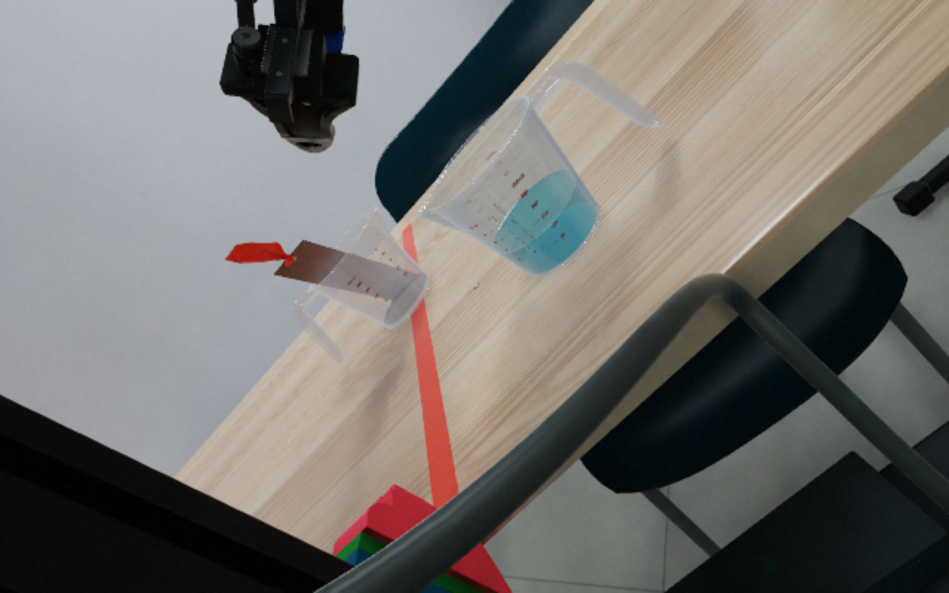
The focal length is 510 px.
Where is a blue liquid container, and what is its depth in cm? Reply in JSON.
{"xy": [556, 220], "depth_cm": 31.4}
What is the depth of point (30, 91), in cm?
101.3
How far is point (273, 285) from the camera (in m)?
1.21
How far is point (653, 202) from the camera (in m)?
0.30
